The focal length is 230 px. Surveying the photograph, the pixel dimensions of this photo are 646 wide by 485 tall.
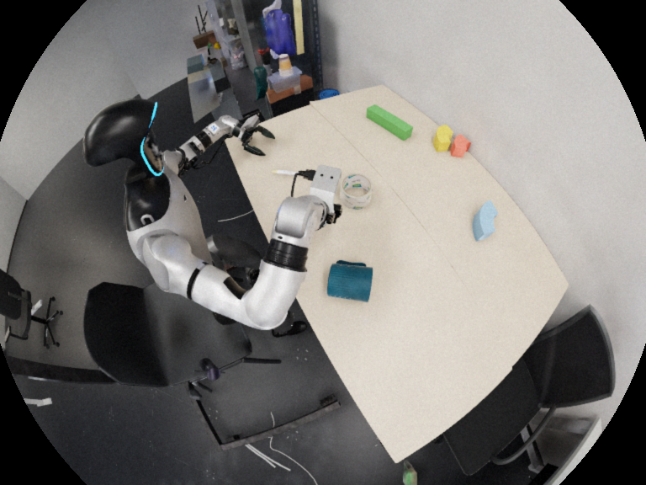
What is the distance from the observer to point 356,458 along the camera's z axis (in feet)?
2.956

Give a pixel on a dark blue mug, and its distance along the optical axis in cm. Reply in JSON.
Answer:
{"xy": [347, 274], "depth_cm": 49.0}

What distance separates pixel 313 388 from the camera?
43.60 inches

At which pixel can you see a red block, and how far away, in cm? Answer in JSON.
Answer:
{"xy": [464, 145], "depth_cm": 69.1}

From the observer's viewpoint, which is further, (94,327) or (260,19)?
(260,19)

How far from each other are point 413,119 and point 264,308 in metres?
0.920

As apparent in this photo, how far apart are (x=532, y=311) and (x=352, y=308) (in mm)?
564

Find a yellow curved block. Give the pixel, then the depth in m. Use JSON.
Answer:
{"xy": [442, 133], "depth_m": 0.717}

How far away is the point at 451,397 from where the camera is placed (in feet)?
1.367

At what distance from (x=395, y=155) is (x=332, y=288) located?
520mm

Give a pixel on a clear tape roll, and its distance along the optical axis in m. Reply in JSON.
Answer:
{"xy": [364, 200], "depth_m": 0.617}

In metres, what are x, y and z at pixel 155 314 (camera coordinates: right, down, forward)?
(-0.804, 0.344, 0.878)

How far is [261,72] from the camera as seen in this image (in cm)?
104.3

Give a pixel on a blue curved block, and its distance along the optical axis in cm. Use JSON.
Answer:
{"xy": [487, 215], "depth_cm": 56.3}

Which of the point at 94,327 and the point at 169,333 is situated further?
the point at 169,333

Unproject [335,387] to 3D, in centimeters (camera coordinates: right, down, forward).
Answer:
(6.7, 79.3, 110.4)

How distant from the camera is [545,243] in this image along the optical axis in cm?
55.9

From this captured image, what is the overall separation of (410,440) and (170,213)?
703mm

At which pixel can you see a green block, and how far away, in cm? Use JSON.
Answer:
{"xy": [403, 135], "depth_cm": 74.5}

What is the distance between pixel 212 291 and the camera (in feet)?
1.011

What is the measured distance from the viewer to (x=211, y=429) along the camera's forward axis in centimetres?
89.9

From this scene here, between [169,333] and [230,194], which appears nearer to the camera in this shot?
[169,333]

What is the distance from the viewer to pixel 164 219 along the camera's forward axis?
33.6 cm
